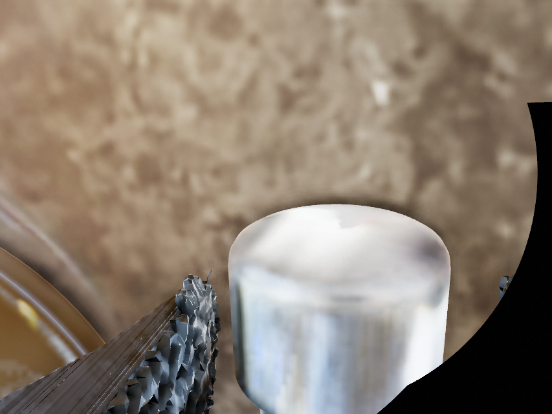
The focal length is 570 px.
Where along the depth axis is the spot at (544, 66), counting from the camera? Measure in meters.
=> I'd say 0.095 m.
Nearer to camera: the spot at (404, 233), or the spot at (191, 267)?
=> The spot at (404, 233), it seems.
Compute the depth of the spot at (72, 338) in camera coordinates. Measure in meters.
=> Somewhere near 0.127 m.
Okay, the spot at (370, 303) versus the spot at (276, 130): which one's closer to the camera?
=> The closer one is the spot at (370, 303).
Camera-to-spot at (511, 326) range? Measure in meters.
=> Approximately 0.017 m.
